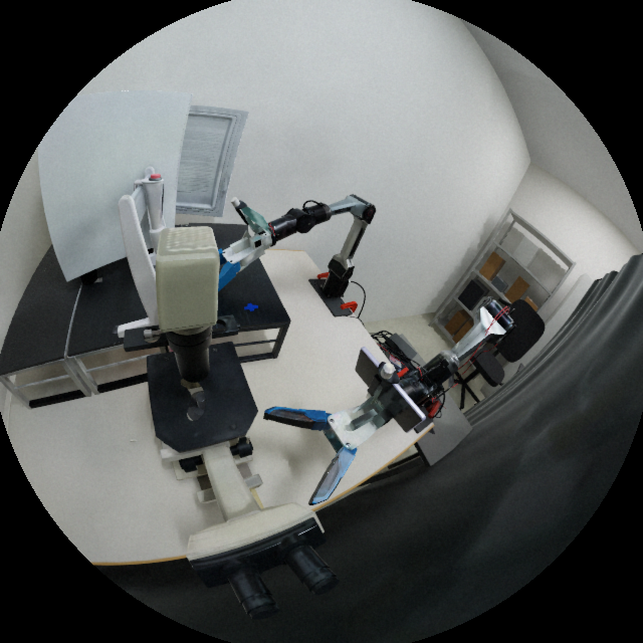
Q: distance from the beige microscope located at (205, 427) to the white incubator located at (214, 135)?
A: They're about 0.863 metres apart.
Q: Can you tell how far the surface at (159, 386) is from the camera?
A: About 0.310 metres from the camera.
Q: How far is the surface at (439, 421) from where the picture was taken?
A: Roughly 0.797 metres from the viewpoint.
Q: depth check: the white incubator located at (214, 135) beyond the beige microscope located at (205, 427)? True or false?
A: true
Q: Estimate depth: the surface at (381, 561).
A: I'd estimate 0.202 metres.
